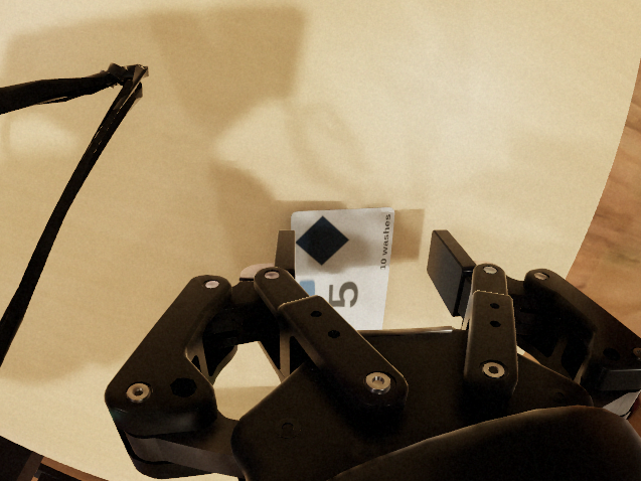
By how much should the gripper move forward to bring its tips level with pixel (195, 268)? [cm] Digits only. 1.2
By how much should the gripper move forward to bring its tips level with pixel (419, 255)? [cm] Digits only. 1.5
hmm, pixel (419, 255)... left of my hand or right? right
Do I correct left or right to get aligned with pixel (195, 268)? left
